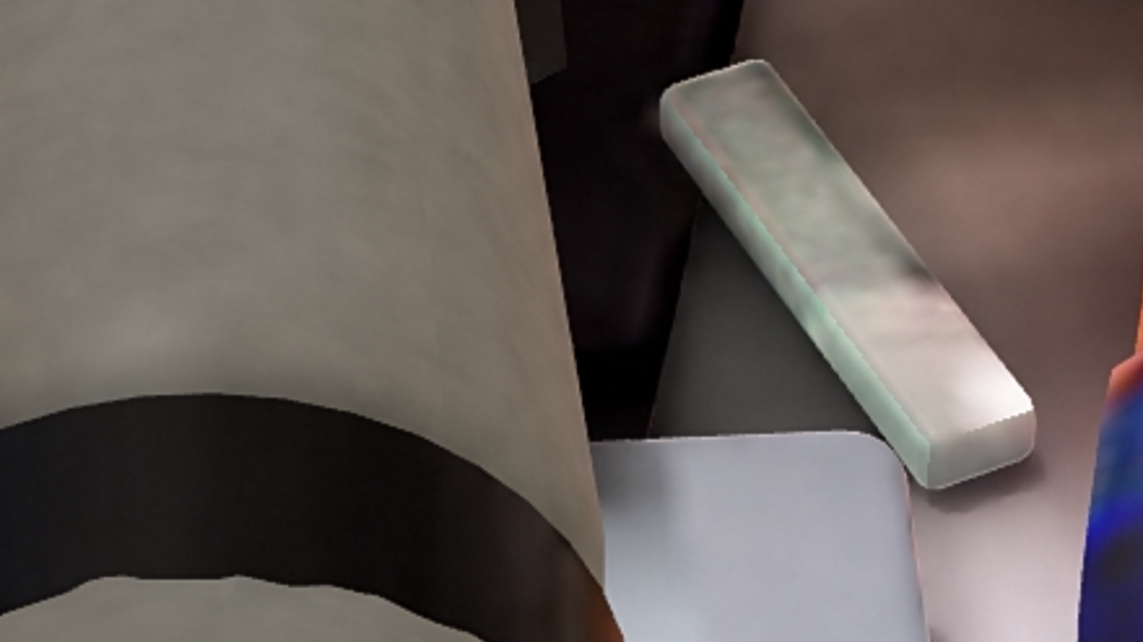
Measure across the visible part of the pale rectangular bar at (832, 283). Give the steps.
Physical size ≈ 1.9 cm
Edge pixels: (792, 313), (901, 232)
Apparent size = √((901 − 792)² + (313 − 232)²) = 136 px
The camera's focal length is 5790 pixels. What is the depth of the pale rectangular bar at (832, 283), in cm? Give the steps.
Distance from the camera = focal length × physical size ÷ apparent size = 5790 × 1.9 ÷ 136 = 80.9 cm
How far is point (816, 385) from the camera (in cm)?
80.2
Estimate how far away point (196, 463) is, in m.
0.397
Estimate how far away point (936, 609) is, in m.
0.772
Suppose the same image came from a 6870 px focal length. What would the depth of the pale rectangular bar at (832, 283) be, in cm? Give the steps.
Distance from the camera = focal length × physical size ÷ apparent size = 6870 × 1.9 ÷ 136 = 96.0 cm
